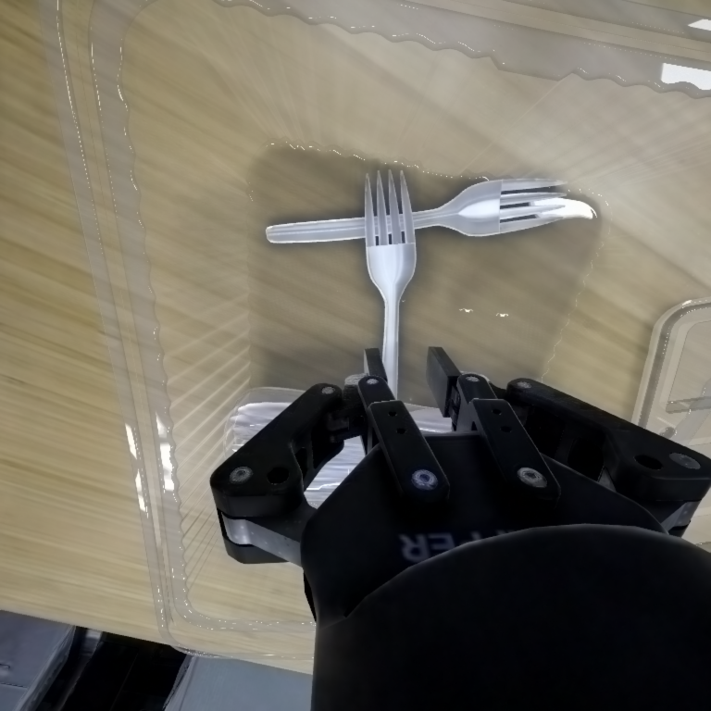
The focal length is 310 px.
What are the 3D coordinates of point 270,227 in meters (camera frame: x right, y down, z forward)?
(-0.045, -0.069, 0.166)

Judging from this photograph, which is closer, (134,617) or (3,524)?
(3,524)

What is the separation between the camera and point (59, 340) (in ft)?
0.630

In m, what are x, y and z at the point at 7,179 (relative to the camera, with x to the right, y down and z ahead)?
(-0.177, -0.090, 0.158)

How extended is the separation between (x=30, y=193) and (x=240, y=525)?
0.673 ft

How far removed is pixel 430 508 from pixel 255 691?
0.707 meters

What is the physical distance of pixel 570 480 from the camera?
0.080 m

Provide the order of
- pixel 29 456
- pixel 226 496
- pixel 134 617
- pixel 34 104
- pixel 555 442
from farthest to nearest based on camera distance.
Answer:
pixel 134 617 > pixel 29 456 > pixel 34 104 > pixel 555 442 > pixel 226 496

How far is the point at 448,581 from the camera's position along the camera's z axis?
3.8cm

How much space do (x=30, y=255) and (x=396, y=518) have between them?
0.235 meters

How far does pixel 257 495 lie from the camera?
0.076 m

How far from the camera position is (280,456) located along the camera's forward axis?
87 millimetres

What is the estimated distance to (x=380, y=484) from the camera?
80mm

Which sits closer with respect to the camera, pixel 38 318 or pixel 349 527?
pixel 349 527

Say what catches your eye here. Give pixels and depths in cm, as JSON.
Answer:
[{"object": "white fork", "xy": [386, 273], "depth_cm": 17.5}]

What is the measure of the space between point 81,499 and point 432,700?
1.039 ft

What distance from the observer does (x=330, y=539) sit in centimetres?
6.7

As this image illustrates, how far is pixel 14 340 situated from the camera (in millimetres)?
191
